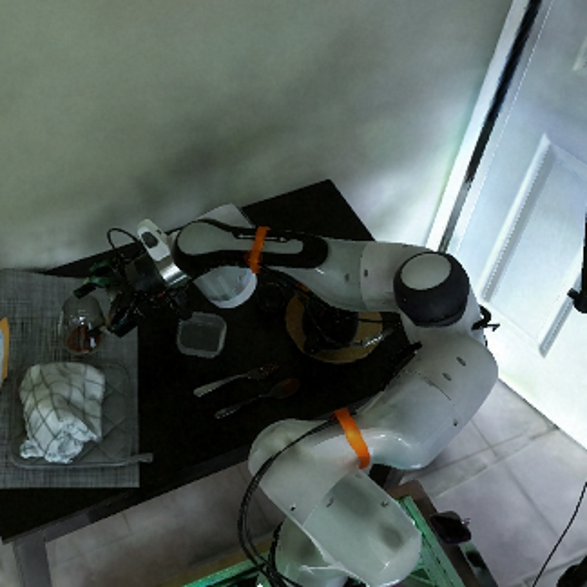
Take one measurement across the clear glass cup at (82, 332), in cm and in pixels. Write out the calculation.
Physical size ≈ 11.1 cm
Edge pixels: (82, 293), (82, 354)
Size in the image = 354 - 293 = 61 px
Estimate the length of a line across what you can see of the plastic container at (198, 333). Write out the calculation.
Physical size ≈ 9.2 cm
Edge pixels: (177, 330), (224, 338)
Size in the image = sqrt((224 - 177)^2 + (338 - 330)^2) = 48 px
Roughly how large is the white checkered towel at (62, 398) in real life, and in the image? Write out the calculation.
Physical size ≈ 18.0 cm
Edge pixels: (62, 362), (62, 461)
Size in the image = 461 - 362 = 99 px
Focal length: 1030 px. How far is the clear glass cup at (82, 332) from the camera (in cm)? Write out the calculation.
Distance = focal length * physical size / size in the image = 1030 * 11.1 / 61 = 187.4 cm
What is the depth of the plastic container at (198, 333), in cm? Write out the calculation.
Distance = focal length * physical size / size in the image = 1030 * 9.2 / 48 = 197.4 cm
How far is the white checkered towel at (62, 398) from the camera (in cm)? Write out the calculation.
Distance = focal length * physical size / size in the image = 1030 * 18.0 / 99 = 187.3 cm
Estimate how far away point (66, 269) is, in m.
2.044
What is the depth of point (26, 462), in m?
1.758
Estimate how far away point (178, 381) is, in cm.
188.0
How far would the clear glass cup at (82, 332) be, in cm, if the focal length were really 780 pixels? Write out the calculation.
Distance = focal length * physical size / size in the image = 780 * 11.1 / 61 = 141.9 cm
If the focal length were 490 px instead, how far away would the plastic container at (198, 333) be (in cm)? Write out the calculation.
Distance = focal length * physical size / size in the image = 490 * 9.2 / 48 = 93.9 cm
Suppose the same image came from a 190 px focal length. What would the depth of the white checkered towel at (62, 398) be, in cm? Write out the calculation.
Distance = focal length * physical size / size in the image = 190 * 18.0 / 99 = 34.5 cm
